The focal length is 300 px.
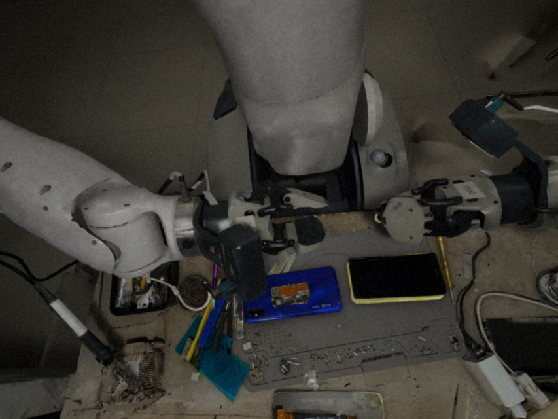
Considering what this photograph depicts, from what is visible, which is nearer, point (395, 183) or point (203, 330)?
point (203, 330)

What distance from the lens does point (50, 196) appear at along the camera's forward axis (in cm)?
31.6

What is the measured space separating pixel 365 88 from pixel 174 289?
17.74 inches

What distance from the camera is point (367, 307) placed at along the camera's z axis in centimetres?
50.7

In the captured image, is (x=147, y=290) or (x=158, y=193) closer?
(x=158, y=193)

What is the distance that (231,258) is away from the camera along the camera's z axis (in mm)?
269

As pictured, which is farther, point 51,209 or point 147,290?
point 147,290

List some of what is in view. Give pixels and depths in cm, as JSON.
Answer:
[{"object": "soldering iron", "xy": [108, 357], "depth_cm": 40.5}, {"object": "small circuit board", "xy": [299, 290], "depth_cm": 51.4}, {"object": "finned metal heat sink", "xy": [137, 359], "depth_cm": 47.4}, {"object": "black phone", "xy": [420, 276], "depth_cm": 49.6}, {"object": "black box", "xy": [170, 296], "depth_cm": 50.0}]

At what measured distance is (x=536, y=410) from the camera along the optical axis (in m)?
0.402

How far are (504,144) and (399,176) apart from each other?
1.867 ft

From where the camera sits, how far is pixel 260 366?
48.3 centimetres

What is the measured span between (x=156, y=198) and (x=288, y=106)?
0.234 metres

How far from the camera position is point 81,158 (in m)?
0.369

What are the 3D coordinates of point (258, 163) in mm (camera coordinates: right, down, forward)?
(-63, -137, 912)

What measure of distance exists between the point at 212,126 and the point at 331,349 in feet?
2.546

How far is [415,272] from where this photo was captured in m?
0.500

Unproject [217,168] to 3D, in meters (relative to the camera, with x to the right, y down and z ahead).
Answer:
(-0.189, -0.124, 0.915)

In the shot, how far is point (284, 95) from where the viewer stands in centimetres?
43.6
